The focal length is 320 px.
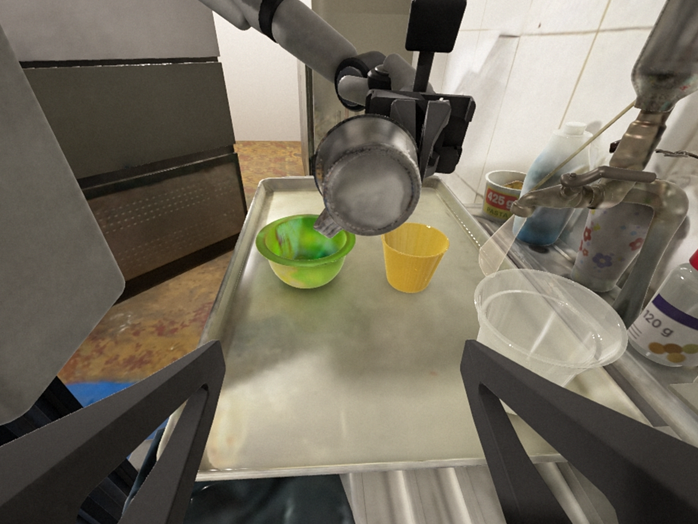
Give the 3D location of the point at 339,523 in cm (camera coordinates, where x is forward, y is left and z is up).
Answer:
(25.1, 0.9, -21.0)

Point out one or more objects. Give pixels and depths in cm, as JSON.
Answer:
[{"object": "tap lever", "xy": [613, 172], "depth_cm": 33.3}, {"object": "wooden stick", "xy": [620, 114], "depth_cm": 42.7}, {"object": "green bowl", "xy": [285, 233], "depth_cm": 48.6}, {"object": "steel mug", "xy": [355, 158], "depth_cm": 20.6}, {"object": "yellow cup", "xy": [414, 257], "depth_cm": 39.6}, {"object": "metal tap", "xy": [662, 200], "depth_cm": 36.7}]

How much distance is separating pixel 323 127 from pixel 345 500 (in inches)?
69.56

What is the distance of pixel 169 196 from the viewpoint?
1479mm

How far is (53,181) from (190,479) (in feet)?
0.903

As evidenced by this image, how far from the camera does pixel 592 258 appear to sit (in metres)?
0.481

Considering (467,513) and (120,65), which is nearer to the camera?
(467,513)

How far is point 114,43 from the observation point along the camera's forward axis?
112.8 cm

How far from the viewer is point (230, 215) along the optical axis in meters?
1.784

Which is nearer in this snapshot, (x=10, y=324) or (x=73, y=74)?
(x=10, y=324)

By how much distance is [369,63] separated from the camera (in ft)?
1.314

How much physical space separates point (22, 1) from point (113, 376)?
126.7 centimetres

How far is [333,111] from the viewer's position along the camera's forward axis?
1.715m

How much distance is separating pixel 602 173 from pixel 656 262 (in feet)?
0.542

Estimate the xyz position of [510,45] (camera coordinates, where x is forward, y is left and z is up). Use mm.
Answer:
(803, -394, 533)

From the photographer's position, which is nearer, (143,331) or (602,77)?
(602,77)

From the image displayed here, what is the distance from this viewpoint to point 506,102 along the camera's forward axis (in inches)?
32.32

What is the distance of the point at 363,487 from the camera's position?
27.8 cm
